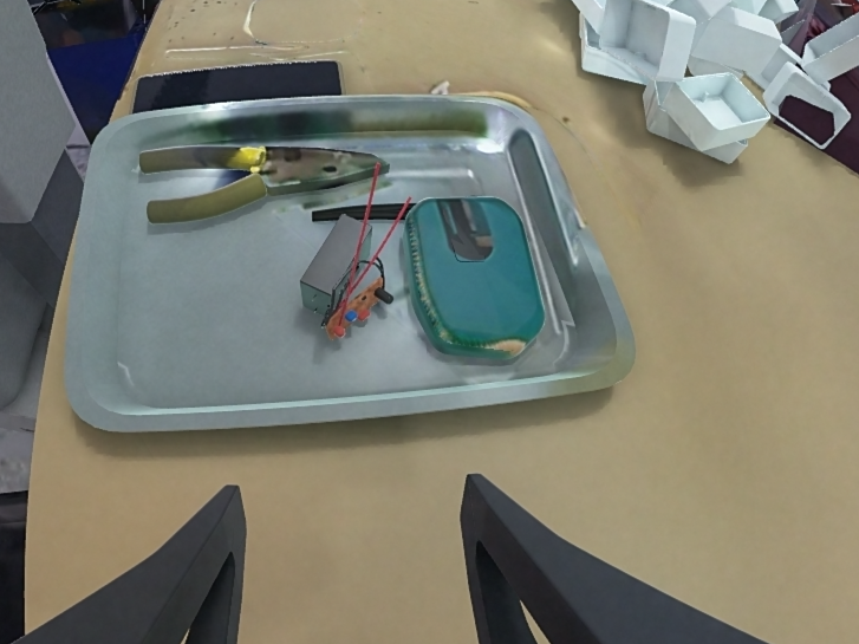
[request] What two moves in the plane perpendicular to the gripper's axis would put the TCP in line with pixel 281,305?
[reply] 1.4 in left / 1.2 in down
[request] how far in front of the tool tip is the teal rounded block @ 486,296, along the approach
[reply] roughly 6.4 in
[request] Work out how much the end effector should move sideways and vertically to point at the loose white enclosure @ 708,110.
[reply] 11.7 in right / 3.5 in up
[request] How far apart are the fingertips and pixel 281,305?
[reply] roughly 7.2 in
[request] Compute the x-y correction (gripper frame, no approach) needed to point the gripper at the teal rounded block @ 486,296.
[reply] 2.8 in right / 0.8 in down
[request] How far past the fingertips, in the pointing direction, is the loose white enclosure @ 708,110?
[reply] roughly 11.4 in
